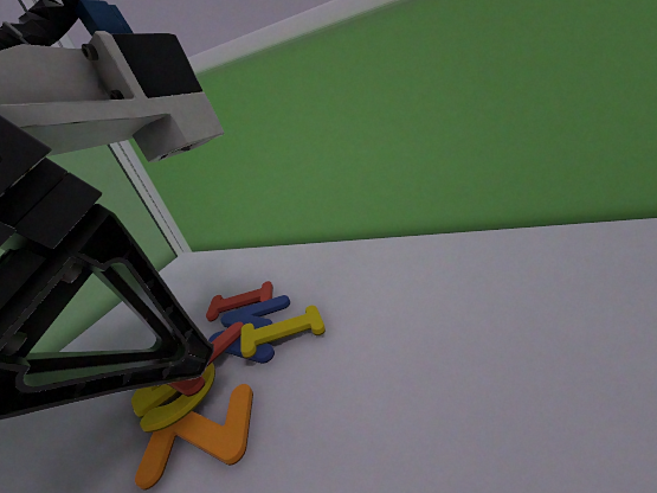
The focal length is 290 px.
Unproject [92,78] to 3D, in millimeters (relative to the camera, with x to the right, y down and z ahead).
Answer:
(-93, -65, 111)

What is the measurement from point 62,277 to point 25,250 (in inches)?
0.44

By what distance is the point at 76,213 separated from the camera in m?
0.080

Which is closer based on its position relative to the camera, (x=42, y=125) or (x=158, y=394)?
(x=42, y=125)

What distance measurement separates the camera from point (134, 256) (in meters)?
0.106

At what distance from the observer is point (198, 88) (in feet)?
0.431

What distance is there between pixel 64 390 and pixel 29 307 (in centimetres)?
3.6

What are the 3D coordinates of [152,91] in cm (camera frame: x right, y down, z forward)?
(-7.3, -6.3, 11.6)

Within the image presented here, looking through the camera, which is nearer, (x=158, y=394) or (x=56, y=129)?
(x=56, y=129)

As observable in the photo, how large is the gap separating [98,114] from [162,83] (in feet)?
0.109

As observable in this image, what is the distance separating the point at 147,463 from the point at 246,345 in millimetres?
56

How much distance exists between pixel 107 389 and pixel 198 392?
43 mm

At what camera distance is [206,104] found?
135 mm

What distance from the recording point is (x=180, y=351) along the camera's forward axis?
0.411 feet

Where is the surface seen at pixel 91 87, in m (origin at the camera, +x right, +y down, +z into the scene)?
(-0.093, -0.061, 0.111)

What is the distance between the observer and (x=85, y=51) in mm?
106

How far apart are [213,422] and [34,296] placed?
83 millimetres

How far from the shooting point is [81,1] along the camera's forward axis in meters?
0.108

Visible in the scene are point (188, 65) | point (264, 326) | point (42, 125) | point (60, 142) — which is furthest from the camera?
point (264, 326)

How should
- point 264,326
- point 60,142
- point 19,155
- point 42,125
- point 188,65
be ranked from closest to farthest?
point 19,155
point 42,125
point 60,142
point 188,65
point 264,326

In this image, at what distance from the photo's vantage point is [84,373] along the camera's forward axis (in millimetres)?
95

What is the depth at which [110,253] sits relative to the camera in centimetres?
10.7

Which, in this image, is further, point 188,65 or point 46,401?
point 188,65
